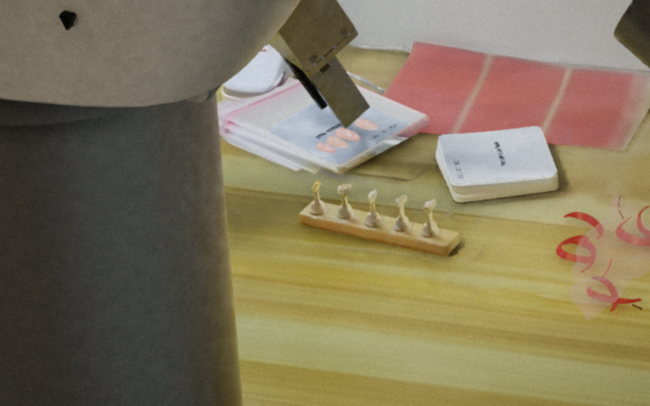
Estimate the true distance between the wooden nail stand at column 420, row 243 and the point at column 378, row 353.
Roughly 0.13 metres.
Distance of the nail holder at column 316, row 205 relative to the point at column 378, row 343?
Roughly 0.16 metres.
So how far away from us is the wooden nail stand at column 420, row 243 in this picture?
Roughly 1.68 metres.
